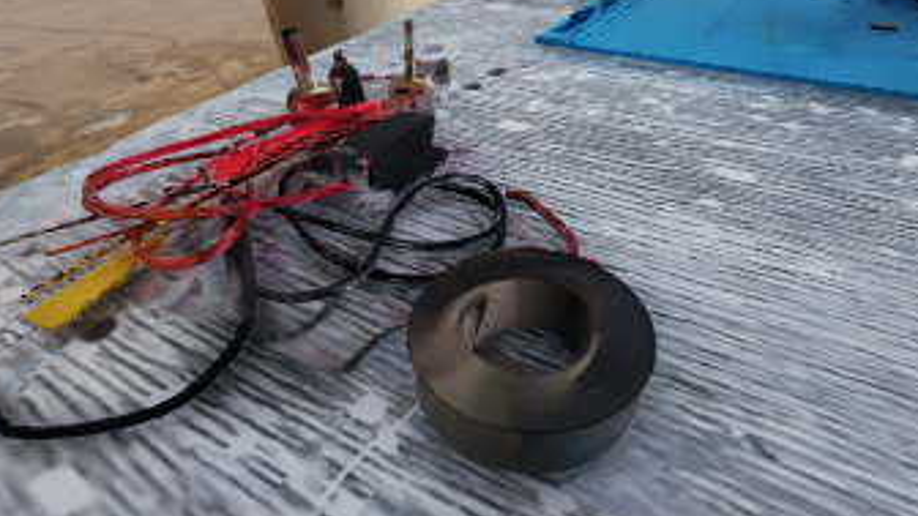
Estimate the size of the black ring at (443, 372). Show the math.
Actual span ~ 5.6 cm
Edges: (410, 361), (655, 361)
Span in pixels = 655 - 410 = 245 px
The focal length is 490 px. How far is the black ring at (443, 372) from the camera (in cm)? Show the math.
Depth = focal length * actual span / span in pixels = 490 * 5.6 / 245 = 11.2 cm
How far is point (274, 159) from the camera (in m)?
0.190
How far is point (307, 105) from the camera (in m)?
0.218
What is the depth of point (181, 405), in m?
0.129
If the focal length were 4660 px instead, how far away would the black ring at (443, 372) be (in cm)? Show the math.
Depth = focal length * actual span / span in pixels = 4660 * 5.6 / 245 = 106.5 cm
